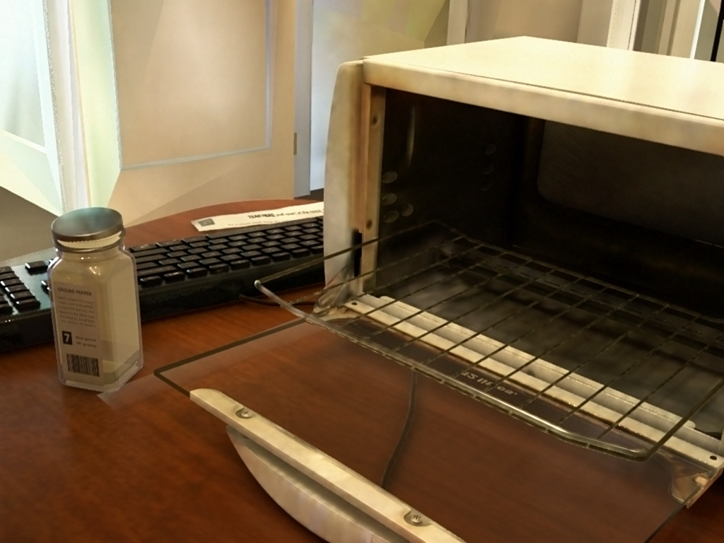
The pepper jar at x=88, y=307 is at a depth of 50.8 cm.
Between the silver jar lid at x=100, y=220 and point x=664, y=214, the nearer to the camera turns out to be the silver jar lid at x=100, y=220.
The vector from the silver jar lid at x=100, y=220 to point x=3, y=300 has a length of 14.0 cm.
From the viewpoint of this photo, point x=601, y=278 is 67.9 cm away.
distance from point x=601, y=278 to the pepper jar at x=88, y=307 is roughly 40.4 cm
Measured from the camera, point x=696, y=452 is 44.4 cm away.
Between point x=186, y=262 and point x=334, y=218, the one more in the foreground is point x=334, y=218.
